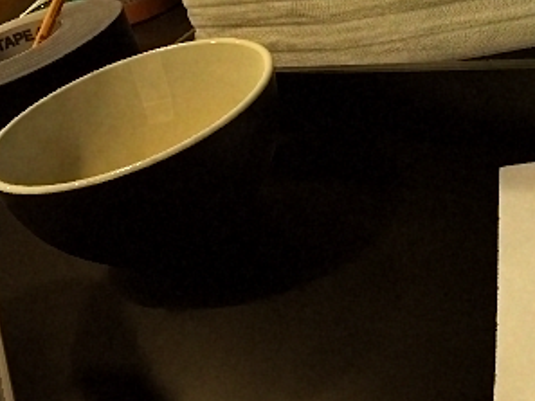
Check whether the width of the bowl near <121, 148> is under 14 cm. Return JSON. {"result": true}
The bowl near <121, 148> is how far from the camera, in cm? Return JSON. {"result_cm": 34.8}
